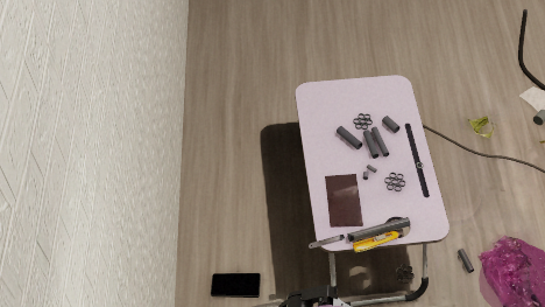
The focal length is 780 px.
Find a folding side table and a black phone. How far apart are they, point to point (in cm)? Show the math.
Folding side table: pixel (419, 207), depth ≈ 247.0 cm
Black phone: pixel (236, 287), depth ≈ 258.6 cm
Difference across the image ≈ 65.0 cm
Depth difference = 258.6 - 247.0 = 11.6 cm
Straight-line distance = sqrt(difference across the image^2 + depth difference^2) = sqrt(65.0^2 + 11.6^2) = 66.0 cm
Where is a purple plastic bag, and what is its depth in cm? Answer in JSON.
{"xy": [519, 269], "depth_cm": 259.1}
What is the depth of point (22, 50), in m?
1.148
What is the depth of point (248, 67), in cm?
321.0
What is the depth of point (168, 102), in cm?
264.5
